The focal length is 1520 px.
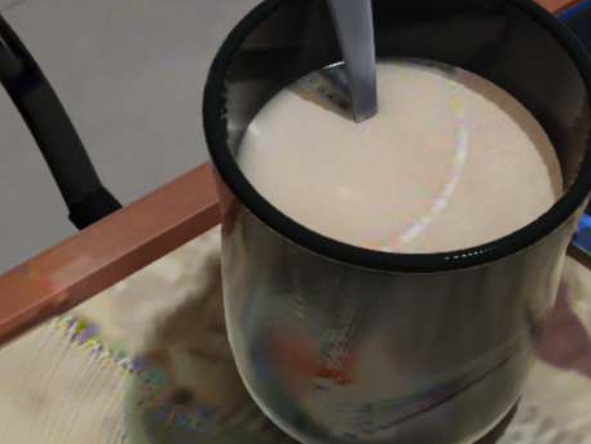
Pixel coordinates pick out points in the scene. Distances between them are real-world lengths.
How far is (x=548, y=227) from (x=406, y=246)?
0.038 m

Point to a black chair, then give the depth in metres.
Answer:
(88, 201), 0.497 metres

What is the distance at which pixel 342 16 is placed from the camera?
1.101ft

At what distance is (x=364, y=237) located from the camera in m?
0.328

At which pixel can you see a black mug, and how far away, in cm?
(464, 225), 33.0 cm

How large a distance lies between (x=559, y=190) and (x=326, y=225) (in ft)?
0.171

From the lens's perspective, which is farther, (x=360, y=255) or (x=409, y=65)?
(x=409, y=65)

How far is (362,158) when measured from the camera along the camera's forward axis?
34.1 cm

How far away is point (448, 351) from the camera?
0.324 metres

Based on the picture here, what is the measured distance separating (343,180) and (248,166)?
2.1 cm

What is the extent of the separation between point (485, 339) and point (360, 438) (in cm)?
4.4

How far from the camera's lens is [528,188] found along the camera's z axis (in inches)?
13.24

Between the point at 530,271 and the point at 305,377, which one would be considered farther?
the point at 305,377

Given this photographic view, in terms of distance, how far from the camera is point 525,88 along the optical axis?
13.64 inches

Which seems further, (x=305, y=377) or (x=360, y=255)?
(x=305, y=377)

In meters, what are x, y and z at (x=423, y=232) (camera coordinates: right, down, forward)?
(0.028, 0.002, 0.329)

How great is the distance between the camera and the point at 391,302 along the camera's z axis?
0.303m

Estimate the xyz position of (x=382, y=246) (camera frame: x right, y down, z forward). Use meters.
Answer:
(0.019, 0.005, 0.326)

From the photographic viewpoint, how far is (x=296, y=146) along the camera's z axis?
343 millimetres
